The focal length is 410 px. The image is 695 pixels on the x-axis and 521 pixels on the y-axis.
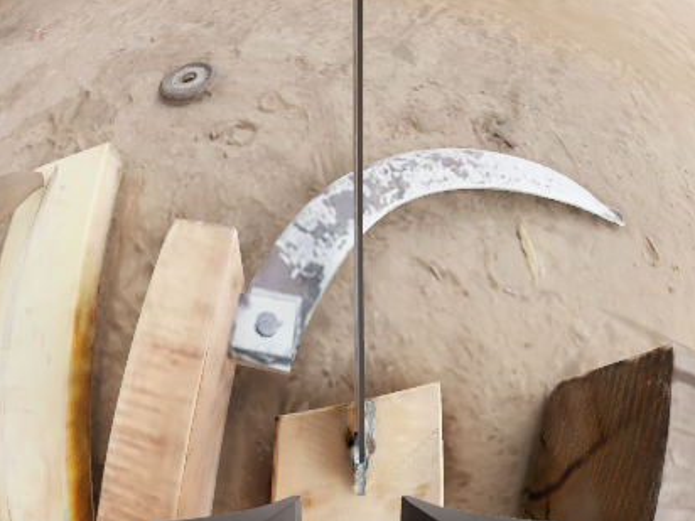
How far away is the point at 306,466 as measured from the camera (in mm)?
173

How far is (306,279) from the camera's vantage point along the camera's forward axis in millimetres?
201

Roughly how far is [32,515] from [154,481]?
134mm

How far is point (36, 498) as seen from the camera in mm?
150

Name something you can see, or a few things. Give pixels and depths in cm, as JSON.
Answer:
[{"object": "pale board", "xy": [334, 449], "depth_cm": 17.7}, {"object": "yellowish board", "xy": [12, 422], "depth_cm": 16.8}]

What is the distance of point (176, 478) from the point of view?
112mm

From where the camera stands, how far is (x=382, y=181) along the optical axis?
0.24 meters

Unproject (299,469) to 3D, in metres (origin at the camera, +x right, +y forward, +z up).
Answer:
(-0.022, 0.172, -0.098)

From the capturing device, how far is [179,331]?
13.4 centimetres

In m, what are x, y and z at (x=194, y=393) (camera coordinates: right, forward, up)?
(-0.051, 0.126, -0.045)

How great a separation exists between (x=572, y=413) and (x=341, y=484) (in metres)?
0.12

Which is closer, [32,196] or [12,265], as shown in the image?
[12,265]

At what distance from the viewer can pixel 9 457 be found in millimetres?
158

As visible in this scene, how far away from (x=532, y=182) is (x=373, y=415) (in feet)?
0.62

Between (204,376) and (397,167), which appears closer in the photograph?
(204,376)

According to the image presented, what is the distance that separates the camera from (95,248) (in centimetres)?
23.9

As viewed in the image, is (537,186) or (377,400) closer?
(377,400)

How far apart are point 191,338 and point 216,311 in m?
0.01
